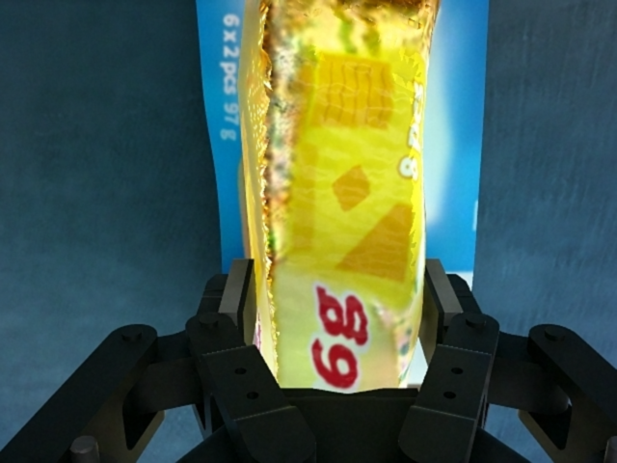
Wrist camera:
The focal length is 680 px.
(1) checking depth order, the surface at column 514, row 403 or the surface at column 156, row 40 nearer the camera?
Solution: surface at column 514, row 403
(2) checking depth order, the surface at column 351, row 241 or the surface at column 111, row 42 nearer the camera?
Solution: surface at column 351, row 241
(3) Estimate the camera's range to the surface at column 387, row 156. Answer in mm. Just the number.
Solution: 172
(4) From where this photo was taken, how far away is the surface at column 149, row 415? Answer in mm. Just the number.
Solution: 168
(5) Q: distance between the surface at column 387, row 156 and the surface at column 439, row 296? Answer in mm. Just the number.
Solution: 43
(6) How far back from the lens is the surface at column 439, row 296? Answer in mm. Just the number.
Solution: 186
